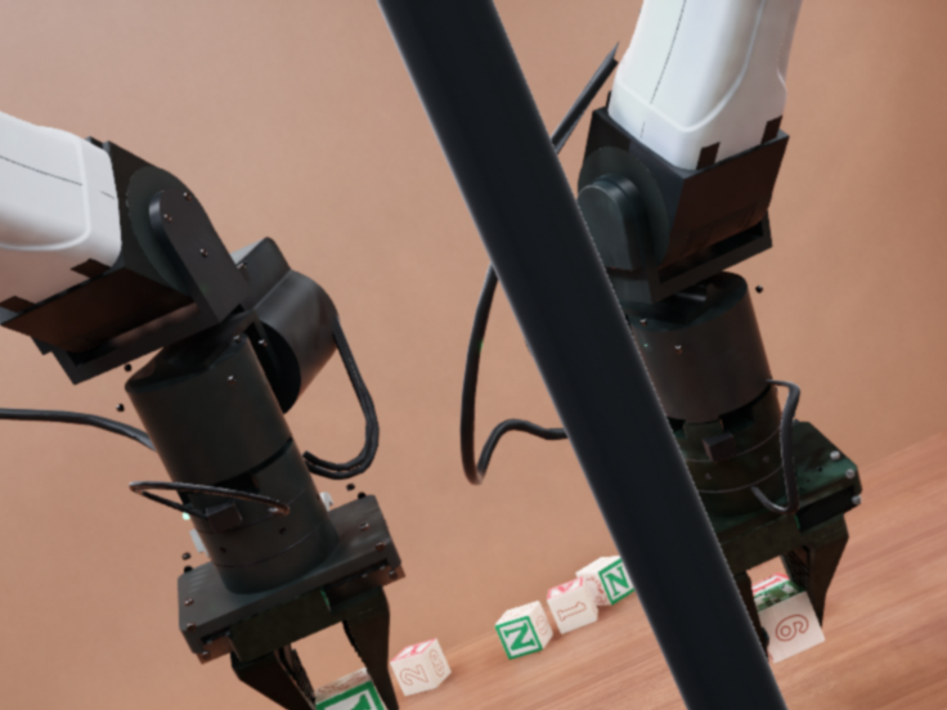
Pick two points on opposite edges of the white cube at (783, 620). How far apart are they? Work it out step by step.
Actual size ≈ 2.8 cm
Edges: (764, 628), (813, 609)
Size in the image = sqrt((813 - 764)^2 + (628 - 609)^2) = 53 px
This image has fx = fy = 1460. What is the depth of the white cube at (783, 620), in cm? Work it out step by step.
Distance from the camera = focal length * actual size / size in the image = 1460 * 2.8 / 53 = 77.1 cm
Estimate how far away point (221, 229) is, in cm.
113.2
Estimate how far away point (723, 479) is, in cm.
69.4
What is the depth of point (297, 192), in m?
1.138
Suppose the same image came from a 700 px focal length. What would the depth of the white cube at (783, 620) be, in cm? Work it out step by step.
Distance from the camera = focal length * actual size / size in the image = 700 * 2.8 / 53 = 37.0 cm
